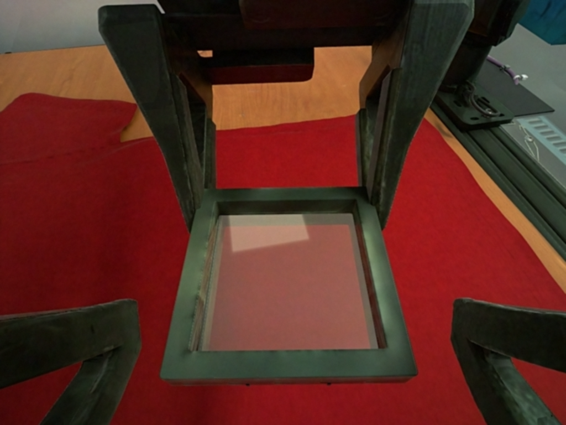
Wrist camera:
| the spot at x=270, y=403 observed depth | 0.199 meters |
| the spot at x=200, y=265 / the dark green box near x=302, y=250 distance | 0.037 meters |
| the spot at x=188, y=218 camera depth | 0.117 meters |
